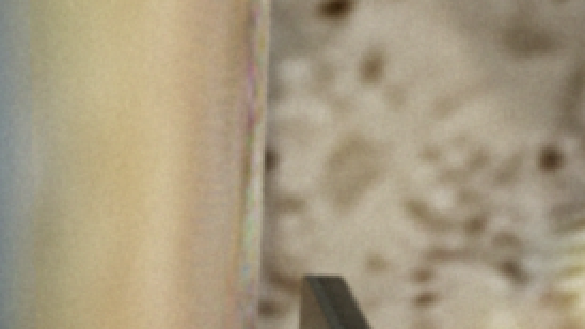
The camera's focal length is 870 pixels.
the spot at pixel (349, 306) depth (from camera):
14 cm
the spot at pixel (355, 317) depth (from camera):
13 cm
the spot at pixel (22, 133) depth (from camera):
11 cm
